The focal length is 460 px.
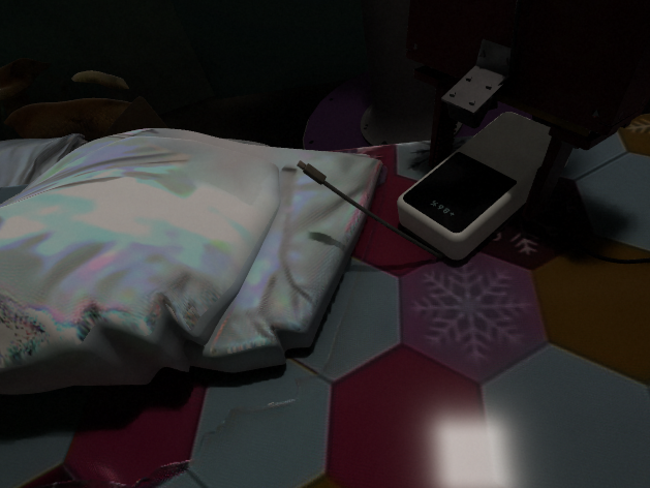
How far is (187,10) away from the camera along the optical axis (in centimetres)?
169.4

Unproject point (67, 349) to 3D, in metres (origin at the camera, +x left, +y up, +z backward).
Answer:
(0.153, -0.063, -0.274)

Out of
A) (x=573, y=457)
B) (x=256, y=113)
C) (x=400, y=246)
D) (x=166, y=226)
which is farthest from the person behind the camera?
(x=256, y=113)

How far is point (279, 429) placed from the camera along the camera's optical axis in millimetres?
308

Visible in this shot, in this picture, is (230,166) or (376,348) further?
(230,166)

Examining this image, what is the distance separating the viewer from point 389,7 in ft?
2.822

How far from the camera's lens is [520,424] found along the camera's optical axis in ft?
0.913

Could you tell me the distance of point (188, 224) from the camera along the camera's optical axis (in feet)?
1.099

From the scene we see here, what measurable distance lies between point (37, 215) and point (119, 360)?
0.114m

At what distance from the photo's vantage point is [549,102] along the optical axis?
0.281m

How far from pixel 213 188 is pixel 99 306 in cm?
13.3

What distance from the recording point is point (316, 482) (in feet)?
0.929

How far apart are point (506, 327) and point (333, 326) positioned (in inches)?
4.84

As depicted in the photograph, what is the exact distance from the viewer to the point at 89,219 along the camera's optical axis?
31.5 centimetres

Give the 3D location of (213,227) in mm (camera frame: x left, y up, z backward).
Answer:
(82, 12, -340)

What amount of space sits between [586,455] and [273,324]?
0.662 feet

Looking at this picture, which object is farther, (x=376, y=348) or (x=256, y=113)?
(x=256, y=113)
